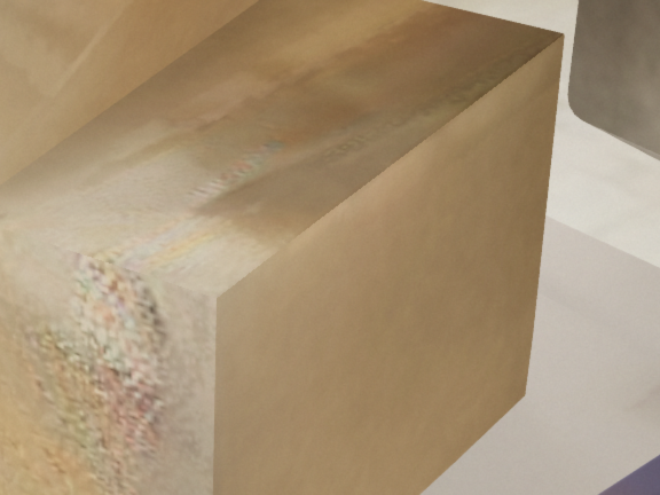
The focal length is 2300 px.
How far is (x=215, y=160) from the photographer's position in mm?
511

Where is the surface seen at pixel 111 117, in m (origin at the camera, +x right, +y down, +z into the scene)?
(-0.050, -0.030, 0.531)

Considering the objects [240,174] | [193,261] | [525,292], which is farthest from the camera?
[525,292]

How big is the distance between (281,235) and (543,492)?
5.43 inches

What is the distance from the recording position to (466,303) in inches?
22.27

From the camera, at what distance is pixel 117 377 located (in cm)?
49.1

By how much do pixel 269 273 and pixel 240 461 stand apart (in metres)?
0.04

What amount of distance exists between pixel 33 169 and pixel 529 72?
12.3cm

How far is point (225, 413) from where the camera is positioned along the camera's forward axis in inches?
19.00

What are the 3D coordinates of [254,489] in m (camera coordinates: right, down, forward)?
(-0.017, 0.053, 0.507)

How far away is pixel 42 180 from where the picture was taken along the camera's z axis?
50.7cm

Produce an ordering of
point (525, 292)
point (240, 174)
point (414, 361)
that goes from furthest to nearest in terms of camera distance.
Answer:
point (525, 292) > point (414, 361) > point (240, 174)

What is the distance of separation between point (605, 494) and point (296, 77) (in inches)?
4.79

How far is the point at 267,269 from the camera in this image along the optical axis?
47.6cm

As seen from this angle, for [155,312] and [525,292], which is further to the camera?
[525,292]

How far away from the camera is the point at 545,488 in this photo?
587mm

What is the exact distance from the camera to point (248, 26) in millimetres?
569

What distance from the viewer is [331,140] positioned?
51.7 cm

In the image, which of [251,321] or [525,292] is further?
[525,292]

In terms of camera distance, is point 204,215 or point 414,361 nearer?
point 204,215

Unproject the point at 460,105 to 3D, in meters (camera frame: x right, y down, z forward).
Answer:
(0.030, -0.032, 0.529)

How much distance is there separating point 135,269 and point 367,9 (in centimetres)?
13.0

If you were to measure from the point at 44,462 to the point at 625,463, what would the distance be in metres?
0.16
